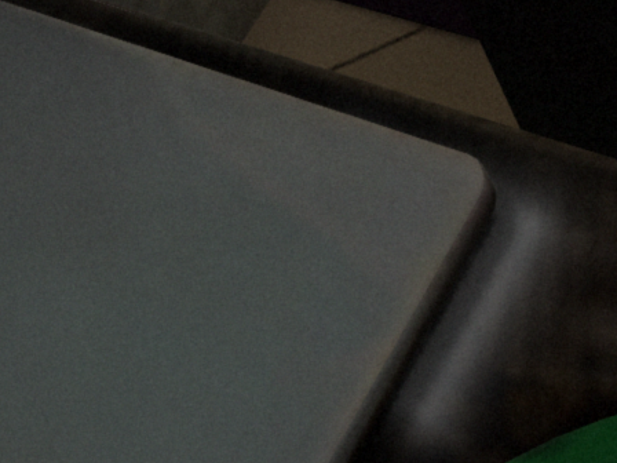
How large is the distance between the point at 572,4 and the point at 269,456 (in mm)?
359

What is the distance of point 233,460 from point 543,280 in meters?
0.056

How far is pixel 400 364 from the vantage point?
146mm

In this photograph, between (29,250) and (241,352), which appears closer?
(241,352)

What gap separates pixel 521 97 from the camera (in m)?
0.562

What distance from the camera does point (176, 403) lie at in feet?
0.514

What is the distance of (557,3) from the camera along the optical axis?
0.452 m

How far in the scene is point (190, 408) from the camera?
0.155m

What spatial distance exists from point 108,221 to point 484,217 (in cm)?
7.4

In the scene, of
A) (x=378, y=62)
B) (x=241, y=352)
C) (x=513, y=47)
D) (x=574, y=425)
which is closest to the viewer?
(x=574, y=425)

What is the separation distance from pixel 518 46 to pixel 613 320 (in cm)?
39.5

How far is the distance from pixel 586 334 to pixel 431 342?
25mm

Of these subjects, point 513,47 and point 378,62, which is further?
point 378,62

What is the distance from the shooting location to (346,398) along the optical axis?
5.63 inches

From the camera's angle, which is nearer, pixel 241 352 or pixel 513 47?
pixel 241 352

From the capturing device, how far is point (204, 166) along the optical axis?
0.178 metres

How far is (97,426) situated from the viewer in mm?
162

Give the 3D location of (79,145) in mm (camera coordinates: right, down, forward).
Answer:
(-47, -18, 196)

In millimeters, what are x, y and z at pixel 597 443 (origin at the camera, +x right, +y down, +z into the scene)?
(34, 25, 108)

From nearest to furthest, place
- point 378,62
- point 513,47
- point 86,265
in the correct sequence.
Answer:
point 86,265
point 513,47
point 378,62

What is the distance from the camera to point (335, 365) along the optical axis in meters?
0.147

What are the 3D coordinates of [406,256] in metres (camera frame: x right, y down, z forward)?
(0.016, 0.004, 0.150)

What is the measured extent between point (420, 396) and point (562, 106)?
429 mm
